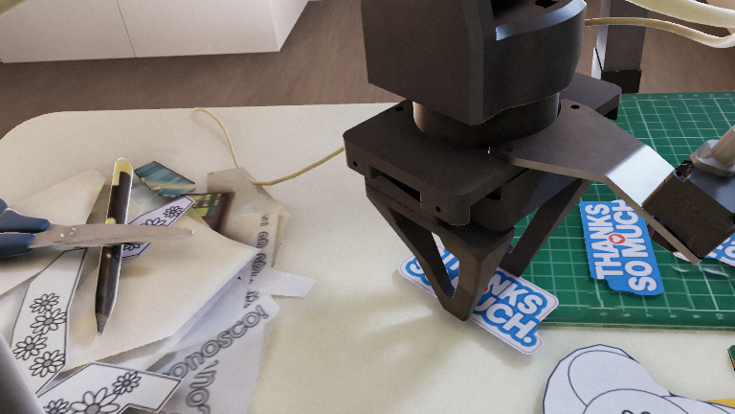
How much farther away does the black pen at column 114, row 257 sit than the white edged sticker at column 505, row 313? Answer: It's 0.050 meters farther away.
Could you estimate how far the blue edged sticker at column 620, row 255 is from the camera? Answer: Around 0.334 meters.
Point column 436, row 374 is how far from the camera? Answer: Point column 436, row 374 sits about 0.292 meters away.
Estimate the camera's range to the blue handled scissors at column 25, row 233. Answer: Approximately 0.376 meters.
Need to know how much deeper point column 270, row 254 is than point column 530, row 227. Answer: Point column 270, row 254 is 0.063 meters farther back.
